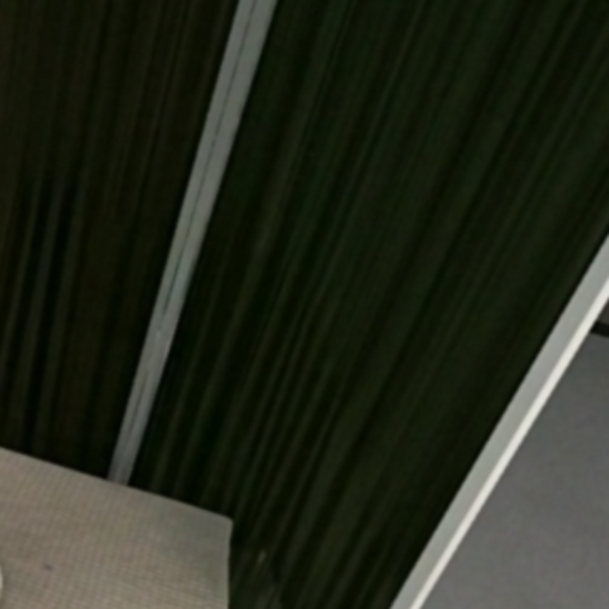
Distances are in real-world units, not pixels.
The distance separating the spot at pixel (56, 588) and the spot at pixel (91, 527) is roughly 0.108 meters.
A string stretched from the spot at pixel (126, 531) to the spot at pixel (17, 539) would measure 0.142 meters.
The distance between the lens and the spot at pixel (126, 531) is 0.866 meters.
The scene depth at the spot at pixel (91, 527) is 0.848 meters.
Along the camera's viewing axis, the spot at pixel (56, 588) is 0.748 meters out.
